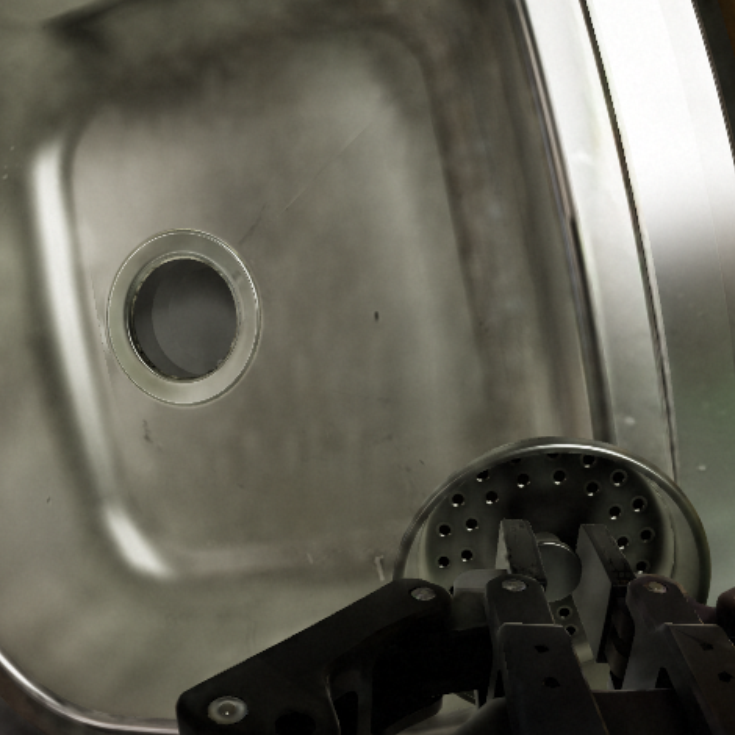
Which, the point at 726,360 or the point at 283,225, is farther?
the point at 283,225

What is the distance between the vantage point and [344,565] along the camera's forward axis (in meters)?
0.39

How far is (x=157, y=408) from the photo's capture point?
41.3 cm

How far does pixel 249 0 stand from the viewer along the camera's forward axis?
344 mm

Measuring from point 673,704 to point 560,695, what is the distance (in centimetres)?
2.2

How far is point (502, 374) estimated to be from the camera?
0.36 m

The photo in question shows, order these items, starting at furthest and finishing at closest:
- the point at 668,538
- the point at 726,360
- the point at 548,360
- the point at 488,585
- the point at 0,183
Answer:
1. the point at 0,183
2. the point at 548,360
3. the point at 726,360
4. the point at 668,538
5. the point at 488,585

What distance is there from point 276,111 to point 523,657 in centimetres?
36.0

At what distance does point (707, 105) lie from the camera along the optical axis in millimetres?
190

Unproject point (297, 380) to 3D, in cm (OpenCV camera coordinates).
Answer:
(-4.4, 0.8, 39.0)

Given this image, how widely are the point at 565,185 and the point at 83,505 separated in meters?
0.38

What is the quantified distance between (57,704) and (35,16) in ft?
1.31

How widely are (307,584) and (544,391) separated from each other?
19.6cm

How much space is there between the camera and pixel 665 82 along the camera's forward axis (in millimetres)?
192

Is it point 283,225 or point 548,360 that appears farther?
point 283,225

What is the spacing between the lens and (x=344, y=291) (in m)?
0.38

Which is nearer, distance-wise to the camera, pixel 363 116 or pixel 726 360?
pixel 726 360

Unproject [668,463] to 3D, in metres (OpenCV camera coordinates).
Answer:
(0.110, 0.035, 0.208)

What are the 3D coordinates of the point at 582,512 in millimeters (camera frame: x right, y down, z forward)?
(59, 40, 161)

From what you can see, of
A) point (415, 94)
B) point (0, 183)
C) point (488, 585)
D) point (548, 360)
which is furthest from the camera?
point (0, 183)

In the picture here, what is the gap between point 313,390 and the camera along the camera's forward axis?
1.275ft

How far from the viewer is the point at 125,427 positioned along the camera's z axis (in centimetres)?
42.0

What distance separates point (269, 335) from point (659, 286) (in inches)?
9.79
